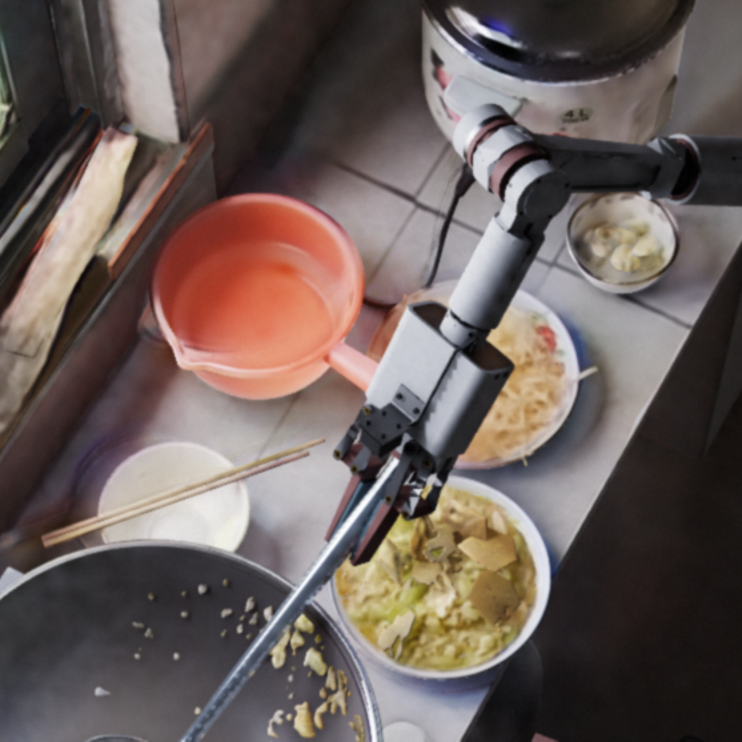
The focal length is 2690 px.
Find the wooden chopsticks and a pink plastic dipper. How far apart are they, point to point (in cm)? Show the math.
Wooden chopsticks: at (136, 505), depth: about 226.7 cm
Pink plastic dipper: at (249, 297), depth: about 242.6 cm
Difference across the image: about 20.3 cm
Depth difference = 242.6 - 226.7 = 15.9 cm
Distance = sqrt(difference across the image^2 + depth difference^2) = sqrt(20.3^2 + 15.9^2) = 25.8 cm
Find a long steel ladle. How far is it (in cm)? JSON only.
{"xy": [359, 517], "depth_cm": 203.0}
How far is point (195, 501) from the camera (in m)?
2.321
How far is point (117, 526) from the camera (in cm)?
229.1
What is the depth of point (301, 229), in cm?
239.1
